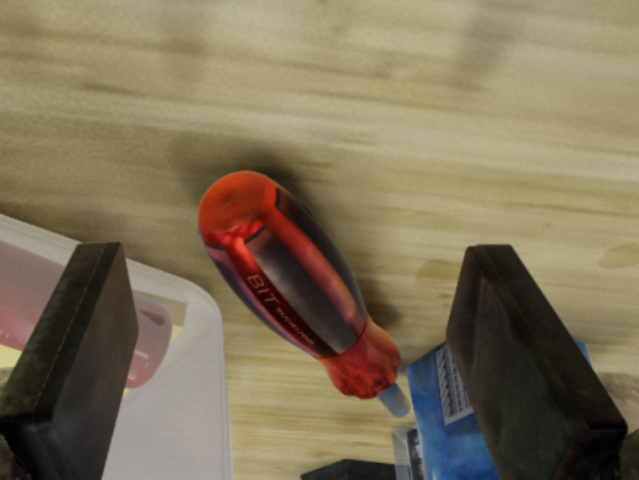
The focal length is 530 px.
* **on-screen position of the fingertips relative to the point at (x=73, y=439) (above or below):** above
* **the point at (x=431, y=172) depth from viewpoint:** 14.5 centimetres
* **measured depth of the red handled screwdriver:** 15.2 centimetres
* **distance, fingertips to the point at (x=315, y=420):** 23.1 centimetres
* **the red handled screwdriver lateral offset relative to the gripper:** 1.4 centimetres right
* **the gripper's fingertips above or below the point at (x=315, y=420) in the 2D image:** above
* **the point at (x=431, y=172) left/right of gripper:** right
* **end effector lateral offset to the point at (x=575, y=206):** 8.6 centimetres right
